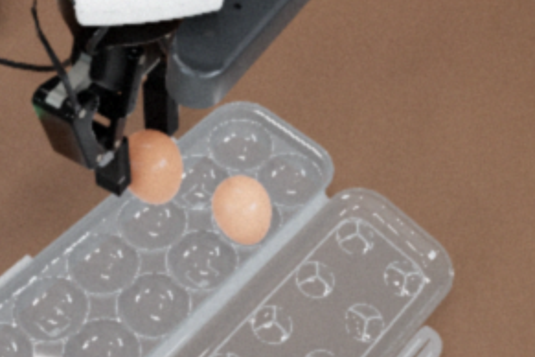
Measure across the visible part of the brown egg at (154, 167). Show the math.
Real size ≈ 4.7 cm
Edge pixels: (153, 203), (156, 130)
Size in pixels = √((156 − 153)² + (203 − 130)²) = 73 px
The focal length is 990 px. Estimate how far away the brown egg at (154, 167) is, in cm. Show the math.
Distance from the camera = focal length × real size ÷ size in pixels = 990 × 4.7 ÷ 73 = 63.7 cm
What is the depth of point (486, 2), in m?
0.894
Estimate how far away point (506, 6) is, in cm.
89.3
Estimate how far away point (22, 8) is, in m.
0.846
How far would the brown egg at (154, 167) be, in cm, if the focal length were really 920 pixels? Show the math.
Distance from the camera = focal length × real size ÷ size in pixels = 920 × 4.7 ÷ 73 = 59.2 cm
